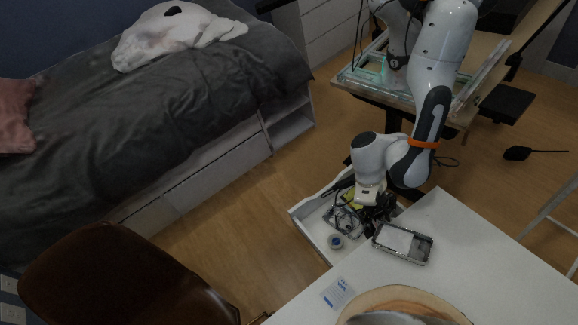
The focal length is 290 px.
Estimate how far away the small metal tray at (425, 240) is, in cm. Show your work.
True size ≈ 8.7 cm
Opposite edges: (396, 256), (407, 229)
Size in the image = √((407 - 396)² + (256 - 229)²) = 29 px
Distance = focal length · true size / size in the image = 290 · 8.7 / 29 = 87.0 cm
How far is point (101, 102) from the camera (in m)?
1.51
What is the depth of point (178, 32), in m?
1.65
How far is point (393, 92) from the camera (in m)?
1.16
